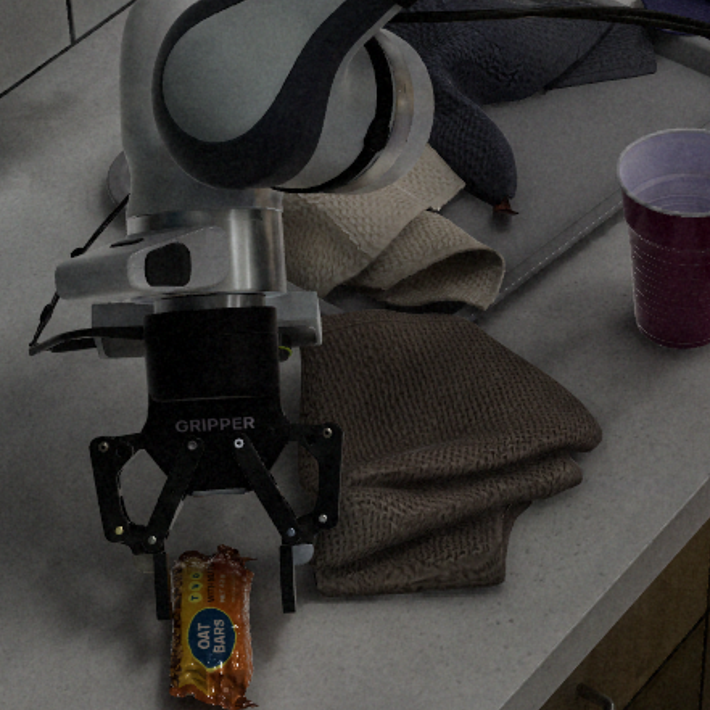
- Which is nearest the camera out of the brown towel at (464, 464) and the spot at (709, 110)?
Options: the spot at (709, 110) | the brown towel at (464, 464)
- the brown towel at (464, 464)
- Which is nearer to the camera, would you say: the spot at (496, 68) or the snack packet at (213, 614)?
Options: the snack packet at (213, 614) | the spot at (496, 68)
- the snack packet at (213, 614)
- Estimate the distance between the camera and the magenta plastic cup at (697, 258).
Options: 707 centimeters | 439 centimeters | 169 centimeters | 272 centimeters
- 169 centimeters
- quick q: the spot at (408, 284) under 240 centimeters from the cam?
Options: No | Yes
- Yes
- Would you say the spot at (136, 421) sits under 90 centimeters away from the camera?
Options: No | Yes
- No
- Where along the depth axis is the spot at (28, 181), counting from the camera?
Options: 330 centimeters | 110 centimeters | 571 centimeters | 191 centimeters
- 191 centimeters
